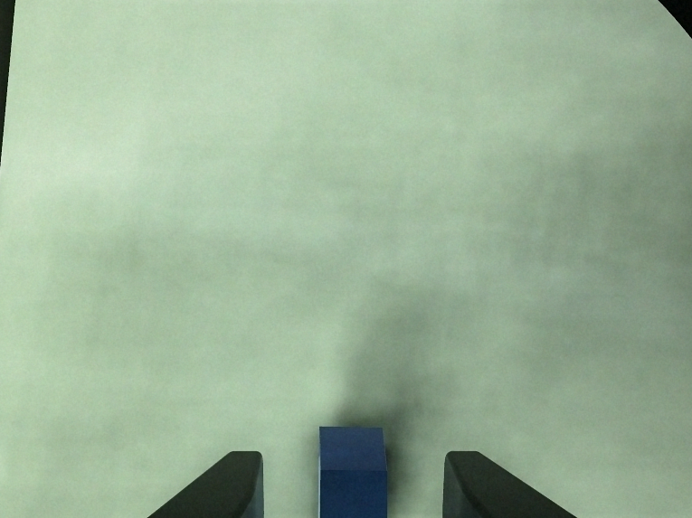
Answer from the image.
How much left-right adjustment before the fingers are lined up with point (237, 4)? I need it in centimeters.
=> left by 1.8 centimeters
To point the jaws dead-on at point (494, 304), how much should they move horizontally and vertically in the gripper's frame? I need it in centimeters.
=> right by 2.4 centimeters; up by 1.2 centimeters
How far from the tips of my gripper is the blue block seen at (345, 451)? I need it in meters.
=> 0.011 meters
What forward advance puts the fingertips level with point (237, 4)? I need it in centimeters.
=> 6.2 centimeters
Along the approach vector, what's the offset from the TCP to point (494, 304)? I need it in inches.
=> 1.5 inches
